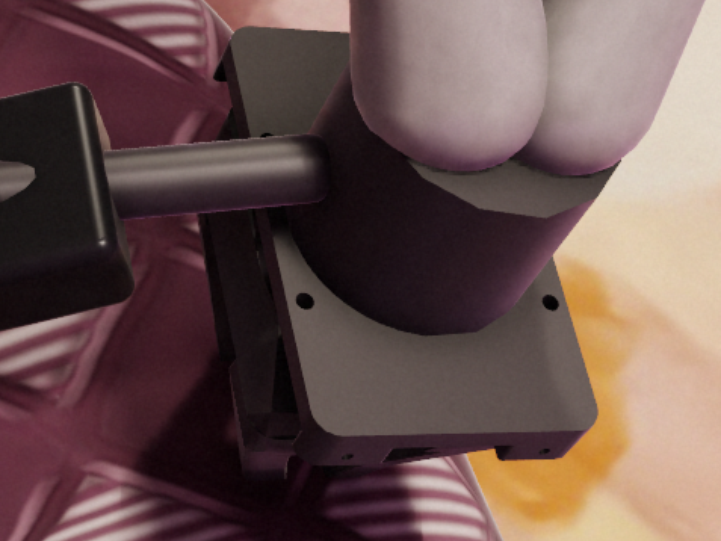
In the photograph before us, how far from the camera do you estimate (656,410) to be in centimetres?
64.5

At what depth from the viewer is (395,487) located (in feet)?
1.67

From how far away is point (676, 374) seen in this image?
2.133 feet

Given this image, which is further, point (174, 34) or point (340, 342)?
point (174, 34)

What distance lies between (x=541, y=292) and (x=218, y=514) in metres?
0.10

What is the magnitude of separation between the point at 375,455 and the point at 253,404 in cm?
3.1

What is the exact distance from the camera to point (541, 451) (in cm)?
44.1

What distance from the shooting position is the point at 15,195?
1.316 ft

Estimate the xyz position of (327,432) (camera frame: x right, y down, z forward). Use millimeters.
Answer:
(-7, 32, 412)

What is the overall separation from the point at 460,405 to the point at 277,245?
1.97 inches

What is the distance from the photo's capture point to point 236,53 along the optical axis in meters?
0.46

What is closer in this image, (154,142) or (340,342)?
(340,342)

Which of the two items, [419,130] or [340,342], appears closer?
[419,130]

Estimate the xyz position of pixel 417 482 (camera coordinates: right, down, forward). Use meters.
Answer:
(0.014, 0.052, 0.517)

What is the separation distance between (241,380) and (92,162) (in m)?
0.07

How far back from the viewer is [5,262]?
1.294 ft

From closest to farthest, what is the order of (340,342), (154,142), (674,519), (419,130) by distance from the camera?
1. (419,130)
2. (340,342)
3. (154,142)
4. (674,519)

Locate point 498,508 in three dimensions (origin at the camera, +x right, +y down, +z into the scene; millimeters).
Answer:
(41, 72, 632)

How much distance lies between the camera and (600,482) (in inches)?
25.00

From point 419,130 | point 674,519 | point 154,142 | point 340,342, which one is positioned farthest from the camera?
point 674,519

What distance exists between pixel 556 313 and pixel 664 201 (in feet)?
0.75

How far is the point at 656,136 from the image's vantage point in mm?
675

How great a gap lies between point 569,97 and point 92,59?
199 mm
